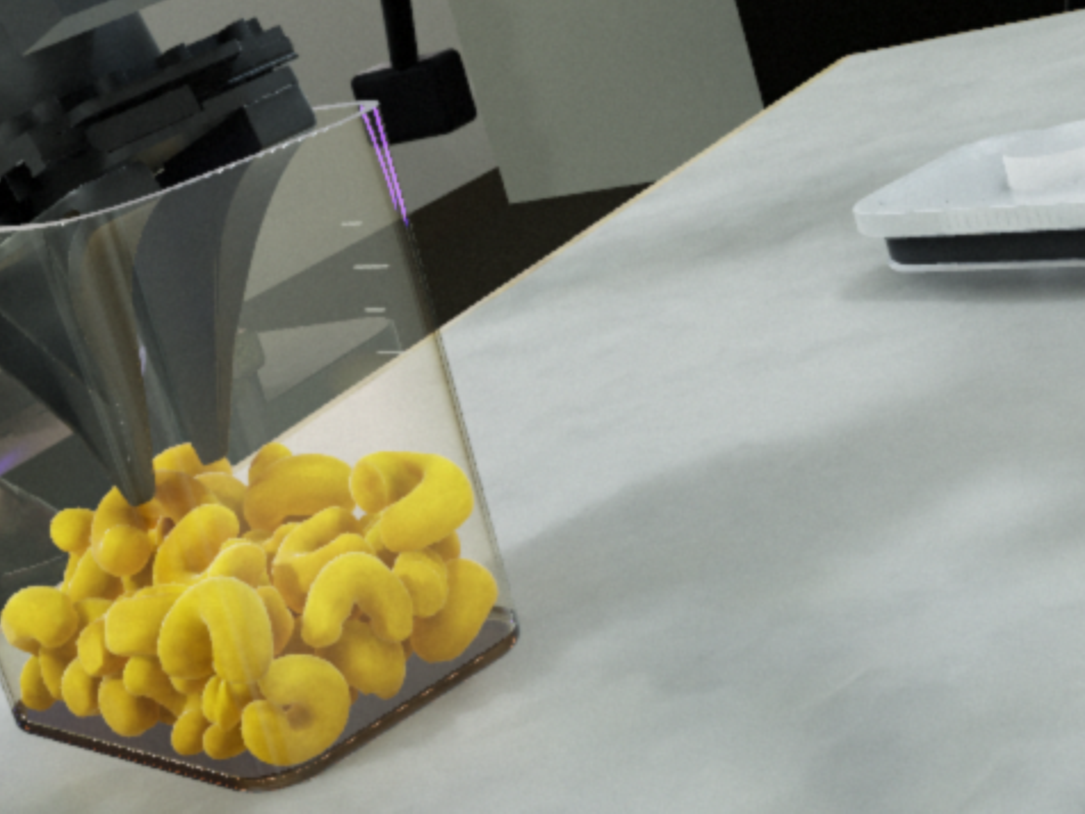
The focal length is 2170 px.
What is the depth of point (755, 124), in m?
1.268
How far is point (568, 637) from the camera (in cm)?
58.4
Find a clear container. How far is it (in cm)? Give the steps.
Location: (185, 607)
Opposite edges: (114, 207), (273, 791)
Size in the image = sqrt((273 - 114)^2 + (791 - 207)^2) = 605 px
True size: about 15.0 cm
Distance from the camera = focal length * true size / size in the image = 2170 * 15.0 / 605 = 53.8 cm
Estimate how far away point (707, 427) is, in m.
0.730
